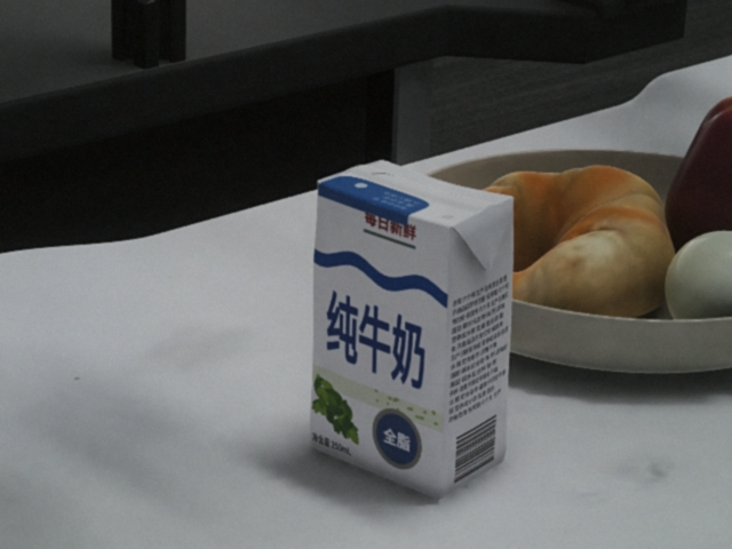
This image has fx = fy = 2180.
As the crow flies, the surface at column 635, row 483 to the surface at column 655, row 260 is 0.149 meters.
The surface at column 321, row 45 and the surface at column 246, row 516 sit about 0.544 meters from each other.
The range from the camera to the surface at column 566, row 125 is 1.184 meters.
By my estimate, the surface at column 246, row 516 is 0.764 meters from the camera.
Looking at the surface at column 691, row 114 and the surface at column 532, row 402, the one further back is the surface at column 691, row 114.
Between the surface at column 635, row 483 and the surface at column 321, row 45, the one that comes first in depth is the surface at column 635, row 483.
